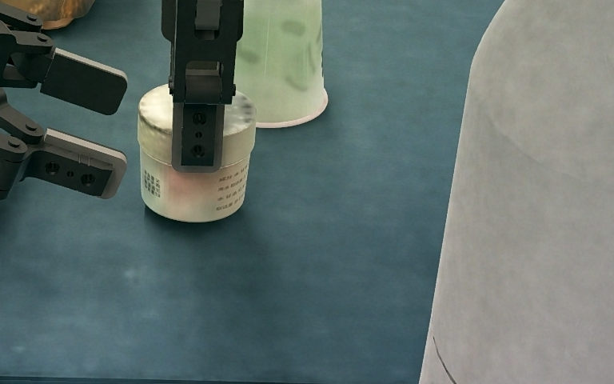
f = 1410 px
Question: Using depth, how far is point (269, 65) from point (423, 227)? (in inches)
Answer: 4.9in

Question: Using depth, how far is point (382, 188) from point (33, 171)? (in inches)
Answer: 7.3in

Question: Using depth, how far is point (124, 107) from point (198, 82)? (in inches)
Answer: 7.3in

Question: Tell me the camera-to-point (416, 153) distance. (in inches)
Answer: 29.0in

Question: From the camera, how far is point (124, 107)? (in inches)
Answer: 29.6in

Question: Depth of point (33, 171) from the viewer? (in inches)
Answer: 23.6in

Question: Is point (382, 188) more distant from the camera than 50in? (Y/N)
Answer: N

